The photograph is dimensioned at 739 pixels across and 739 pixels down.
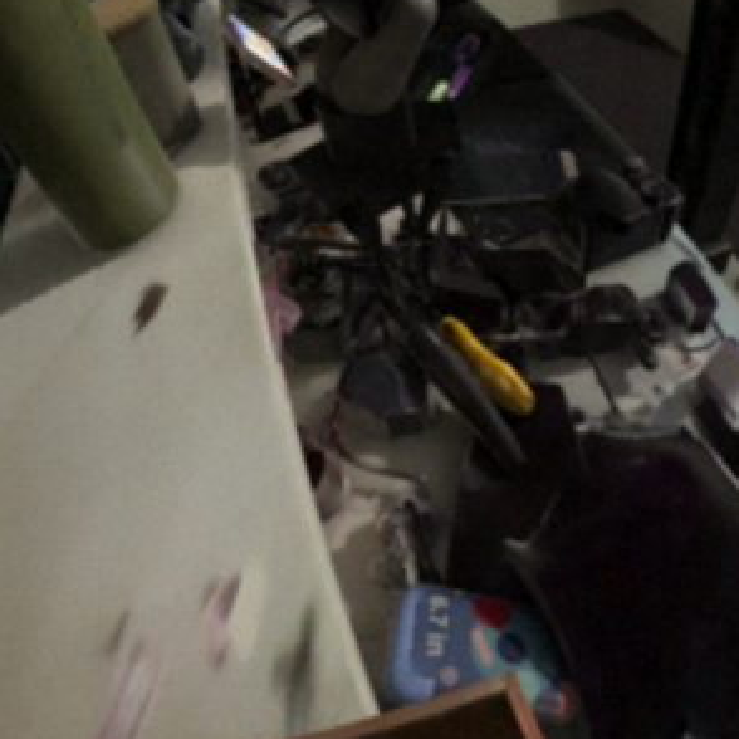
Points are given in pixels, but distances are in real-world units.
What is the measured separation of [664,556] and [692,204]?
0.866m

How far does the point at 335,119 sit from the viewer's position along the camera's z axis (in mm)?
329

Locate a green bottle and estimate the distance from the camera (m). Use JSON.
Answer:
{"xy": [18, 38], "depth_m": 0.199}

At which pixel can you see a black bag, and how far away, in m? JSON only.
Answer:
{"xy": [725, 672], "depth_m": 0.273}

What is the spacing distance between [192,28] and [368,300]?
11.12 inches

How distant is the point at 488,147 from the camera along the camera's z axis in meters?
0.608

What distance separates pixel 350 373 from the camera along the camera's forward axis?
449mm

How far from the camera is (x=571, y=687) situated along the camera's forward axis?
0.283m

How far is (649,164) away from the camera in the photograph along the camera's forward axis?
156.0cm

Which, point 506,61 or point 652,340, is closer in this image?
point 652,340

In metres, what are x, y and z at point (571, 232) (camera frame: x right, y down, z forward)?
(0.169, -0.115, 0.478)

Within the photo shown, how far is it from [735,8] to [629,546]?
2.504 ft

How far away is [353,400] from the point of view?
1.424 feet

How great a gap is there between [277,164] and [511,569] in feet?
1.590

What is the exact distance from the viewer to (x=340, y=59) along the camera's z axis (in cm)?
31.7

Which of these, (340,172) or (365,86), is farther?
(340,172)

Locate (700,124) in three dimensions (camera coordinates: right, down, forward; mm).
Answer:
(542, -409, 837)

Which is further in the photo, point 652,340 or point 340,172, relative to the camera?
point 652,340

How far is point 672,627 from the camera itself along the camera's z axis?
0.284 metres
